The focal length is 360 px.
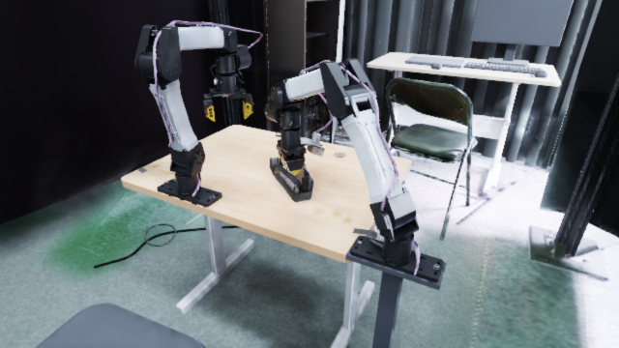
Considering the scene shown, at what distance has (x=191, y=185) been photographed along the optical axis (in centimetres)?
103.3

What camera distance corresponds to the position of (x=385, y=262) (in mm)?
797

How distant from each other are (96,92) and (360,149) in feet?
5.168

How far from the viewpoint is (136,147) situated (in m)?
2.055

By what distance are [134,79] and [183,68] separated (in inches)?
14.00

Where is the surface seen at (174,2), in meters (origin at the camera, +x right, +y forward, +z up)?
(-0.773, 2.079, 0.984)

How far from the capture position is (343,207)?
3.335 feet

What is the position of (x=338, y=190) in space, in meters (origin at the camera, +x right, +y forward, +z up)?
(0.089, 1.099, -0.051)

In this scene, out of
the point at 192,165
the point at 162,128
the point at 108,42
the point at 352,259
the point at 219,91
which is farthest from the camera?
the point at 162,128

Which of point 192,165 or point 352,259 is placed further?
point 192,165

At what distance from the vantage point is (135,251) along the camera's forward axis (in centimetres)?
175.2

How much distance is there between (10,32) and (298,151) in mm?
1359

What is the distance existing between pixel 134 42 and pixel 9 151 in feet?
2.570

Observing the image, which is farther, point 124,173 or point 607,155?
point 124,173

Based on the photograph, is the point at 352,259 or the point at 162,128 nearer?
the point at 352,259

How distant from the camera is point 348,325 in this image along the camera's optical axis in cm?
132.0

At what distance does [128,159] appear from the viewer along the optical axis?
6.662 feet

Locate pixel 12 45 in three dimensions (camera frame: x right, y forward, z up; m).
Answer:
(-1.216, 1.484, 0.524)

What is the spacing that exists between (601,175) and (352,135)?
1.393 metres

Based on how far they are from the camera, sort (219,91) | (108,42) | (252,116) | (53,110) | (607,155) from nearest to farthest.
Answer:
(219,91) < (607,155) < (53,110) < (108,42) < (252,116)

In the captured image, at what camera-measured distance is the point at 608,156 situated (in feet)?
4.975

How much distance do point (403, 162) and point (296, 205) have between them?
46.7cm

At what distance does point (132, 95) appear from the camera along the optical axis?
1957 mm
